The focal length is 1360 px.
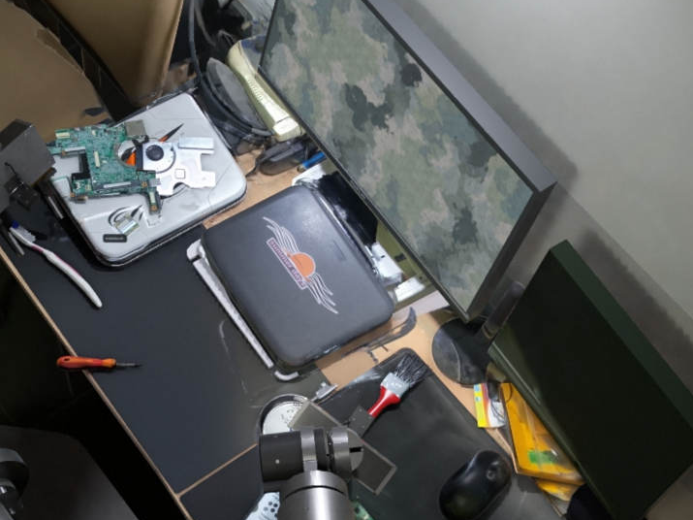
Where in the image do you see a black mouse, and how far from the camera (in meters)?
(488, 470), 1.903 meters

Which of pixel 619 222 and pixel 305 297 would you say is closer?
pixel 619 222

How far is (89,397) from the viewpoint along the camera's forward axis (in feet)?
8.994

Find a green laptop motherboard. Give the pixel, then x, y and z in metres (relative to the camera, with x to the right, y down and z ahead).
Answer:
(74, 141), at (-0.418, -0.182, 2.080)

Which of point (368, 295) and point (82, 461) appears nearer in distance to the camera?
point (368, 295)

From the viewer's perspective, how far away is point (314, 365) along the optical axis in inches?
78.60

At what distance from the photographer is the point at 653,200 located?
1670 millimetres

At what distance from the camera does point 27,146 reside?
1.919 m

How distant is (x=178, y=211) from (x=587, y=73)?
71.1 cm

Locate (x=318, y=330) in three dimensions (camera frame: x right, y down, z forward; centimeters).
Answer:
(-4.1, 10.2, 198.2)

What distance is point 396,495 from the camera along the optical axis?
1.913 meters

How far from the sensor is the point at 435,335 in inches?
79.92

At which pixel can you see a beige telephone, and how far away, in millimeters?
(286, 128), 2100 millimeters

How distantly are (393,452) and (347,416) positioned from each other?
84mm

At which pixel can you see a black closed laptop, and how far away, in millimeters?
[303,271], 2027 millimeters

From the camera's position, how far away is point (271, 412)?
6.405ft

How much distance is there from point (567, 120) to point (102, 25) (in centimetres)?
93.6

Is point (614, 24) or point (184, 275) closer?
point (614, 24)

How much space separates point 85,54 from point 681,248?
4.194 feet

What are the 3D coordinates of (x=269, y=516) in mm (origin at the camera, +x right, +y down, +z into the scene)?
(-105, 351, 1872)

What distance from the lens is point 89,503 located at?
7.404 ft
